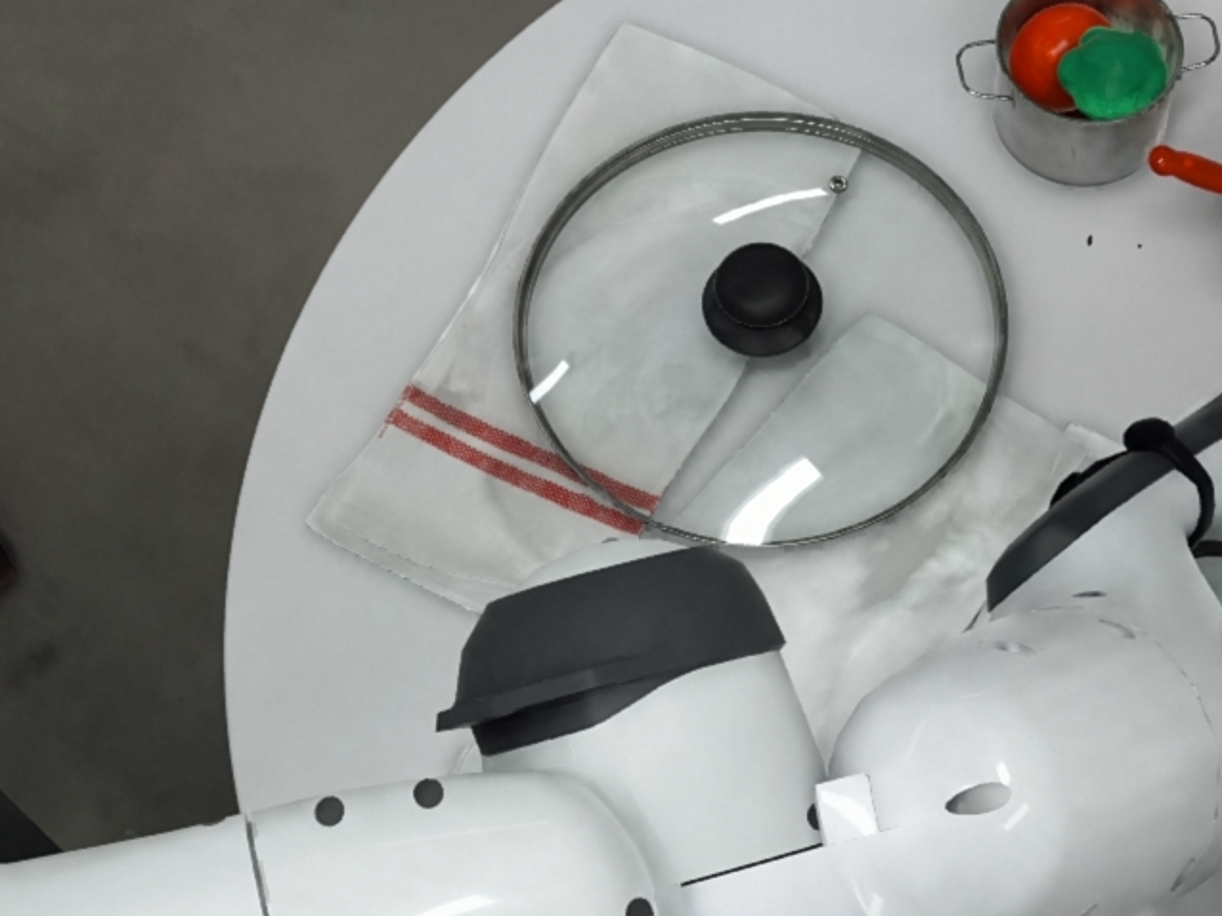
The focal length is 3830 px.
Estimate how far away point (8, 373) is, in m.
2.72
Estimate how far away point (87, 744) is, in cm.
257.8
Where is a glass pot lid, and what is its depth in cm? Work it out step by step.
Pixel: (729, 358)
Edges: (512, 329), (1007, 329)
Span in the image = 1007 - 512 = 495 px
Actual span ≈ 24.5 cm
Depth = focal length × actual span / span in the image = 3830 × 24.5 / 495 = 189.6 cm
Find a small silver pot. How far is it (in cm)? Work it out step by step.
Pixel: (1123, 146)
Edges: (1000, 16), (1166, 125)
Span in the image = √((1166 - 1000)² + (125 - 16)²) = 199 px
Actual span ≈ 10.0 cm
Depth = focal length × actual span / span in the image = 3830 × 10.0 / 199 = 192.5 cm
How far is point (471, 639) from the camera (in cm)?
122.4
